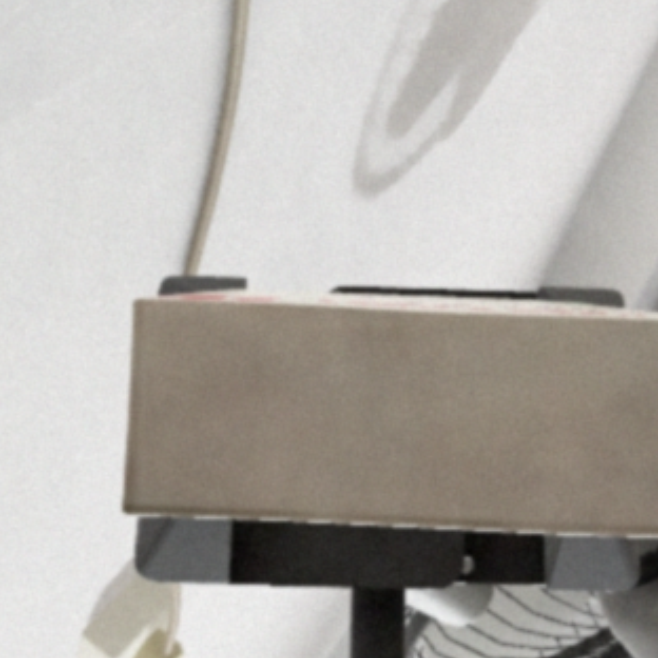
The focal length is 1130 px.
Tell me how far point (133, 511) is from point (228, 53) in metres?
0.43

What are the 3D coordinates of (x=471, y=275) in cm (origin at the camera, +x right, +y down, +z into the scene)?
(20.1, -7.7, 158.9)

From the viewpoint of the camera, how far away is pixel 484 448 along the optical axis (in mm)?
124

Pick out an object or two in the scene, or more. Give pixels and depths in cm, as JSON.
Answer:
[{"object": "small white box", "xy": [201, 443], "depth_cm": 12.6}]

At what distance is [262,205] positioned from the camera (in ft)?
2.29

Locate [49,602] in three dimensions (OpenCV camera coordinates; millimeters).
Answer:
(-179, 173, 769)

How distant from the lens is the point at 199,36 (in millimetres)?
501

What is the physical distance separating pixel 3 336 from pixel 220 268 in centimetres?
20.7

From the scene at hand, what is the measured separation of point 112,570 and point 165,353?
76.1 centimetres

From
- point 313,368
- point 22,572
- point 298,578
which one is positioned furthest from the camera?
point 22,572

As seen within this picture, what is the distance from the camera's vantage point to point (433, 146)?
3.249 feet

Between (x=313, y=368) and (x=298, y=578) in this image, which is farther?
(x=298, y=578)

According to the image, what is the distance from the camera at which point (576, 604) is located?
93.0cm

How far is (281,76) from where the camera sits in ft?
2.00

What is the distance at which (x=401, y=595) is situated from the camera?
297mm

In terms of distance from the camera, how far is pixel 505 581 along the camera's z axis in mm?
279

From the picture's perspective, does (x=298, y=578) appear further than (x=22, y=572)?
No

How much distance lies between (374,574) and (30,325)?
0.31 m
